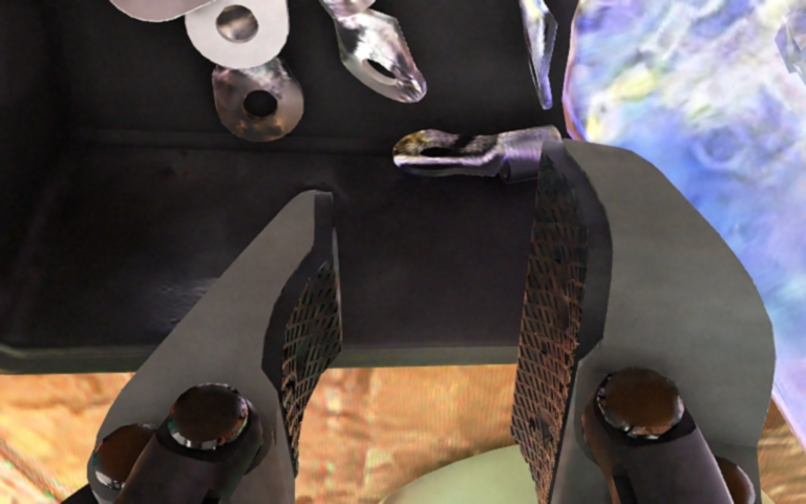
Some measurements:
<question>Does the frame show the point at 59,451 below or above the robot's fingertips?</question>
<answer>below</answer>
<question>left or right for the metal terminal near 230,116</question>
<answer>left</answer>
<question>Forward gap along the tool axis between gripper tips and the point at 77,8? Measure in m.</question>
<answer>about 0.073 m</answer>
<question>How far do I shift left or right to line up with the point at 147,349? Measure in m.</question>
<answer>left: 0.063 m</answer>
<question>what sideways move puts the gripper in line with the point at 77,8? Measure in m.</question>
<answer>left: 0.085 m</answer>
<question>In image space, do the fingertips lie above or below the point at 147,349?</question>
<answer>above</answer>
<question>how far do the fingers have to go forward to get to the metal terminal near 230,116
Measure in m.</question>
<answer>about 0.073 m</answer>
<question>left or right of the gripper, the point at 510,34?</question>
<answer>right</answer>
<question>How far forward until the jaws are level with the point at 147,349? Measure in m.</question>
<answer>about 0.015 m</answer>
